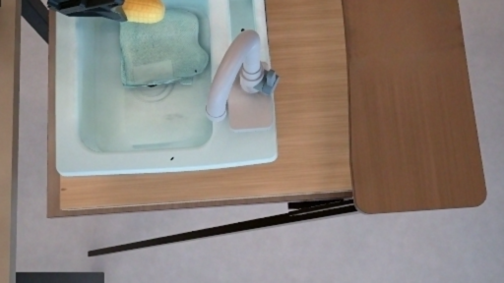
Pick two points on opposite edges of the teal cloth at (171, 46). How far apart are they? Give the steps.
Real size ≈ 10.3 cm
Endpoints: (121, 49), (199, 45)
Apparent size = √((199 − 121)² + (49 − 45)²) = 78 px
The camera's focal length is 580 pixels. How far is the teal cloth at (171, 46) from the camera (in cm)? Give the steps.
Distance = focal length × real size / apparent size = 580 × 10.3 / 78 = 76.6 cm
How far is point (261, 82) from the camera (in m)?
0.658
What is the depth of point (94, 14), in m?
0.657
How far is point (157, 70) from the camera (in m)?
0.759
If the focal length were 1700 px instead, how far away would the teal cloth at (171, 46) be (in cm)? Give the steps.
Distance = focal length × real size / apparent size = 1700 × 10.3 / 78 = 224.5 cm
